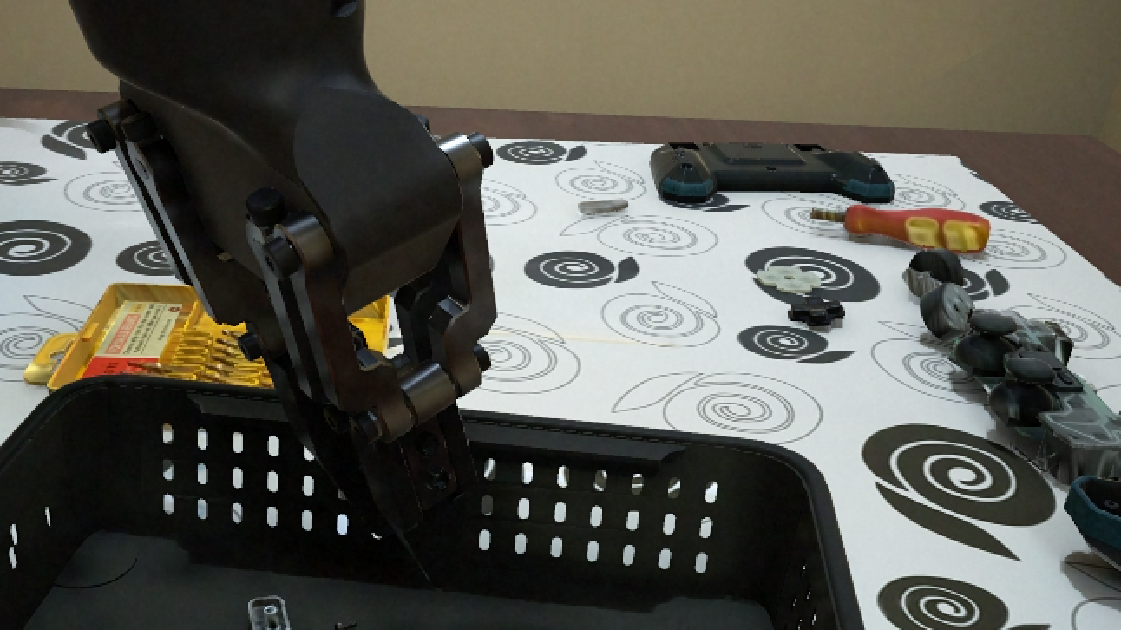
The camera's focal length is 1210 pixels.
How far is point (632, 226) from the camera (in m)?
0.706
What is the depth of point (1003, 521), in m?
0.454
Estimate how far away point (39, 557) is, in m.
0.366
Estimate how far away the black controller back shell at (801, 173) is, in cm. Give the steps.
Real size ≈ 15.0 cm
Edge pixels: (651, 172), (888, 174)
Size in the image = √((888 - 651)² + (174 - 172)²) = 237 px
Distance from the camera = focal length · real size / size in the image = 1210 · 15.0 / 237 = 76.6 cm
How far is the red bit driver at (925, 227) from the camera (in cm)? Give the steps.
Real size ≈ 9.9 cm
Edge pixels: (812, 210), (989, 237)
Size in the image = √((989 - 812)² + (237 - 210)²) = 179 px
Distance from the camera = focal length · real size / size in the image = 1210 · 9.9 / 179 = 66.9 cm
